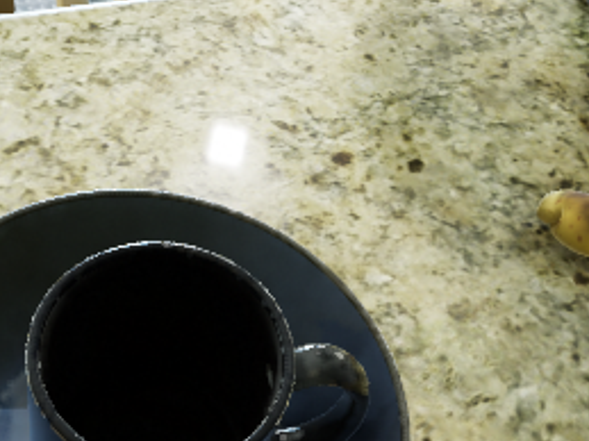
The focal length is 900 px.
Q: Camera-to-dark mug at (158,342) range? I need it in millimeters.
A: 348 mm
Q: Is it the point at (221,37) or the point at (455,439) that's farther from the camera?
A: the point at (221,37)
Q: Is it the case that the point at (546,337) lies farther from the camera than the point at (7,267)? Yes or no?
A: yes
